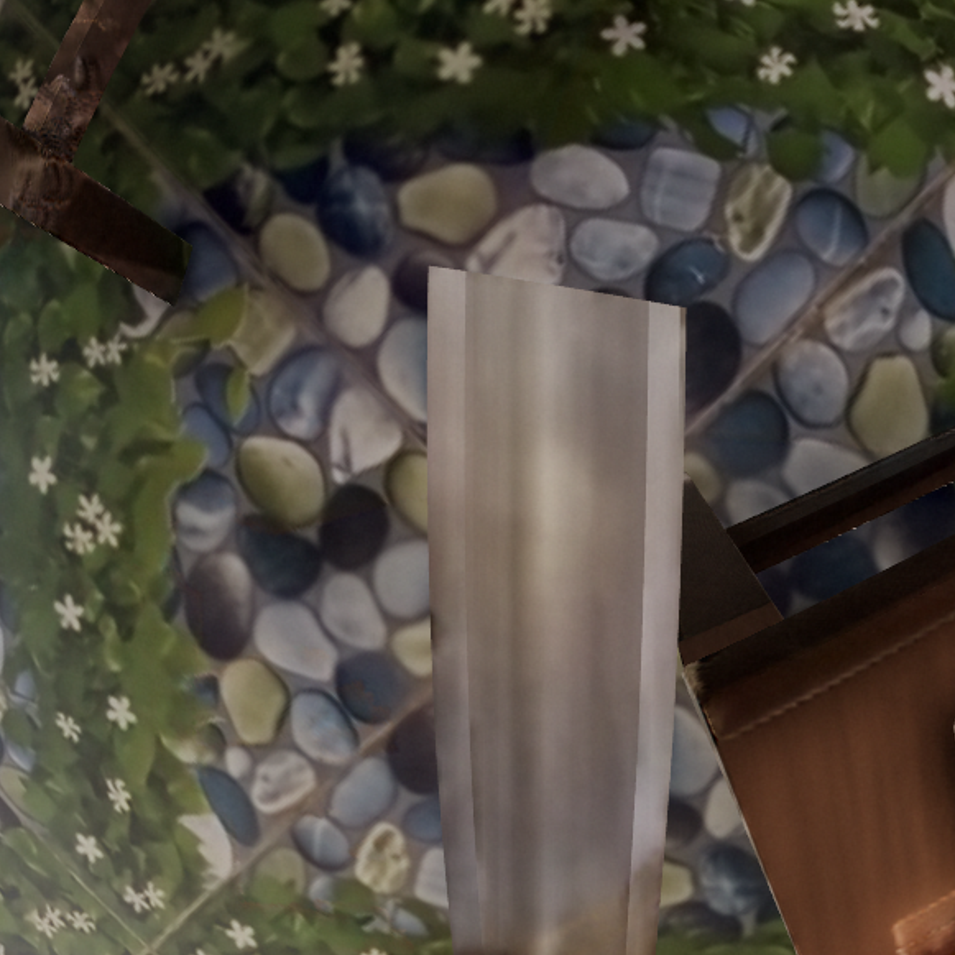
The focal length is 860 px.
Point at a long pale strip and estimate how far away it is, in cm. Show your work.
Location: (553, 806)
Edges: (435, 742), (671, 742)
Size in pixels = 671 - 435 = 236 px
True size: about 2.3 cm
Distance from the camera = focal length * true size / size in pixels = 860 * 2.3 / 236 = 8.4 cm
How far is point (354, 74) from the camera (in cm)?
41.3
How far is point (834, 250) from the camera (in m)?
0.41
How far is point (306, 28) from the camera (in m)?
0.41
